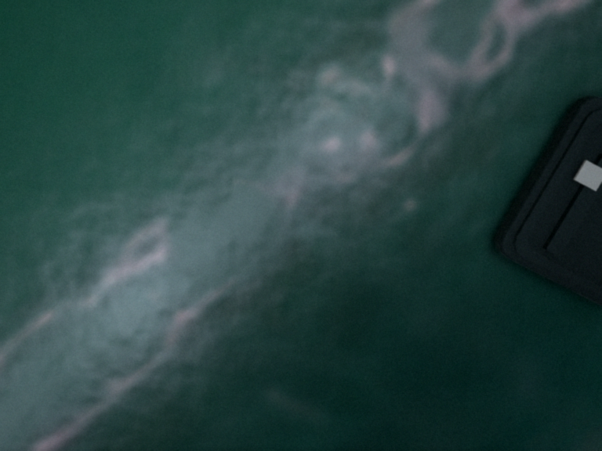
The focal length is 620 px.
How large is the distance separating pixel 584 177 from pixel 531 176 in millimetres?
11

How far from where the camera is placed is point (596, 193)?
13.4cm

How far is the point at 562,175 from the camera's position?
0.438 feet

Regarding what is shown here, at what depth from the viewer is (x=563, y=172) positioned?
0.133 m

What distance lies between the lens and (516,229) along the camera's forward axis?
13.7cm

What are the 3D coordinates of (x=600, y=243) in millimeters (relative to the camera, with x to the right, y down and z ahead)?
(67, 4, 138)

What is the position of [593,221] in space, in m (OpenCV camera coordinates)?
(0.065, -0.001, 0.137)

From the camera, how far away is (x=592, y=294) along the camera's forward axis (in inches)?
5.55

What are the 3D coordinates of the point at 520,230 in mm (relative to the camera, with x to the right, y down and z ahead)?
(48, 1, 136)

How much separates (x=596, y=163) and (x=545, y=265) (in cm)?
2.4

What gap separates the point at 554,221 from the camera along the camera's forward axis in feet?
0.450

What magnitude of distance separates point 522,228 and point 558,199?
10mm

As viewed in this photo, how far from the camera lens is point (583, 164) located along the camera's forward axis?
13.2 centimetres

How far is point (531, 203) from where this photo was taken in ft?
0.447

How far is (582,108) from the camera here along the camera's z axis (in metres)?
0.132
